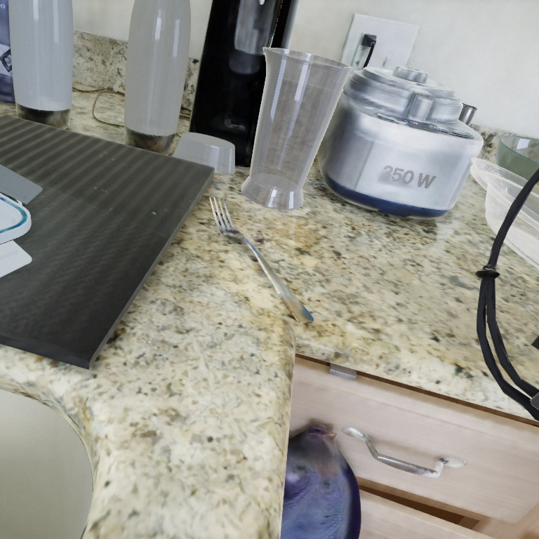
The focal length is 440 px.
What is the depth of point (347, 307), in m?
0.421
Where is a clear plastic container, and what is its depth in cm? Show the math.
Pixel: (290, 121)
Edges: (277, 209), (308, 53)
Size in the image = √((308 − 277)² + (209 − 53)²) = 159 px
Real size ≈ 20.4 cm
Depth = focal length × real size ÷ size in the image = 440 × 20.4 ÷ 159 = 56.5 cm
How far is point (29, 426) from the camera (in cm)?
31.6
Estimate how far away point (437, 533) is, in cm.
49.9
